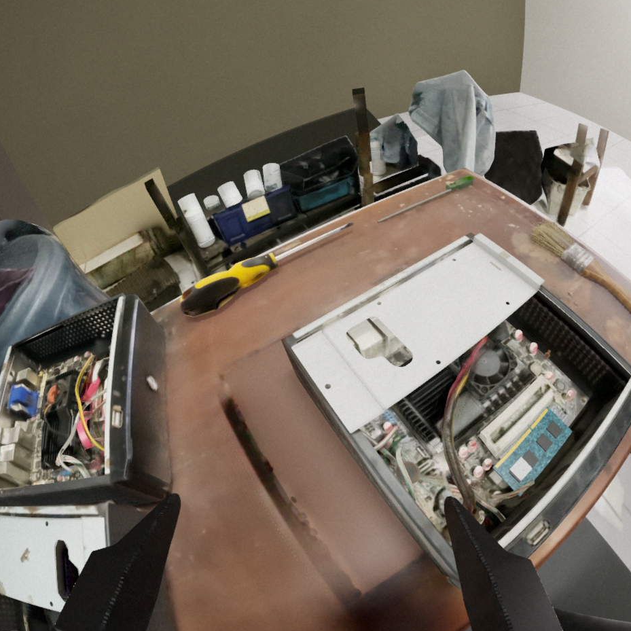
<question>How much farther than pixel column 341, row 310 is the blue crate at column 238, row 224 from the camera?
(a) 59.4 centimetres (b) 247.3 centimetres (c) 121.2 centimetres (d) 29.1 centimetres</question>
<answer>c</answer>
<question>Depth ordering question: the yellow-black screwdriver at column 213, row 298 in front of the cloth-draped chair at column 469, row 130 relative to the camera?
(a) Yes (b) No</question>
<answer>a</answer>
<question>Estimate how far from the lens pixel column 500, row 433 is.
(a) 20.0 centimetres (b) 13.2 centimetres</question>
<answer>a</answer>
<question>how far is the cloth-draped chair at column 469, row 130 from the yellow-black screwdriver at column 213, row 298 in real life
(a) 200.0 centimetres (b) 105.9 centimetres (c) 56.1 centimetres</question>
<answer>b</answer>
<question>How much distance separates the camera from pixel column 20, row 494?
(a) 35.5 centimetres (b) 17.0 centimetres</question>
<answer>b</answer>
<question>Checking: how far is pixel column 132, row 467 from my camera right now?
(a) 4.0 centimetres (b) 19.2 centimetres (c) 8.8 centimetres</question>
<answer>b</answer>
